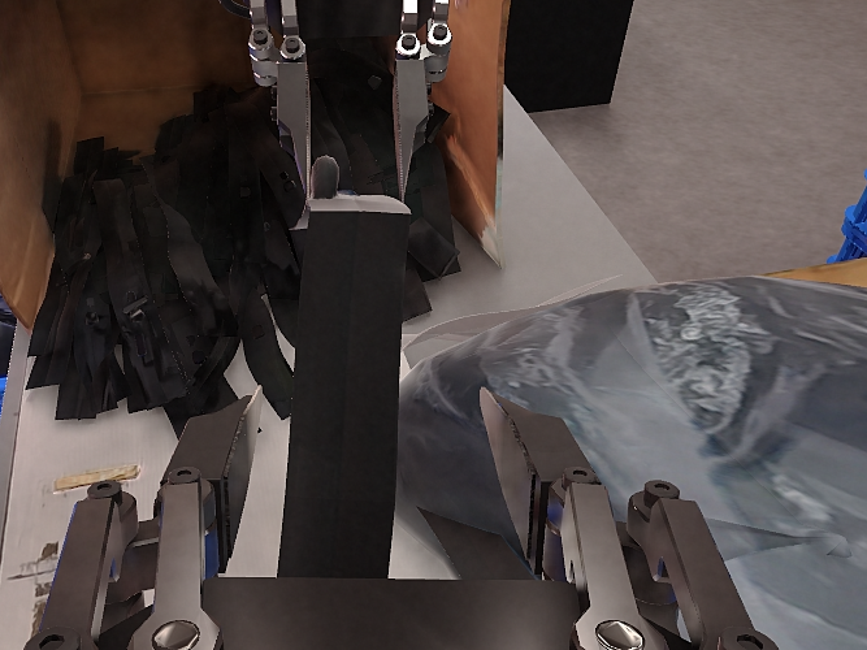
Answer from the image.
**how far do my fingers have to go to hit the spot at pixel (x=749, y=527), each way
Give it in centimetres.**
Right 18.9 cm, down 13.4 cm and forward 14.4 cm.

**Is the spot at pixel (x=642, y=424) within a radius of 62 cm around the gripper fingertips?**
Yes.

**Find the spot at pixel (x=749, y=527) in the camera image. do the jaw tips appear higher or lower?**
Higher.

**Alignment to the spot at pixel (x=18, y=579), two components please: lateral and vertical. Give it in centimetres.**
Left 22.3 cm and down 24.1 cm.

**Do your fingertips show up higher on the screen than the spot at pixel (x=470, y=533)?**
Yes.

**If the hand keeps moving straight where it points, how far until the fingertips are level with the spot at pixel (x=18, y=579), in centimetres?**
About 24.9 cm.

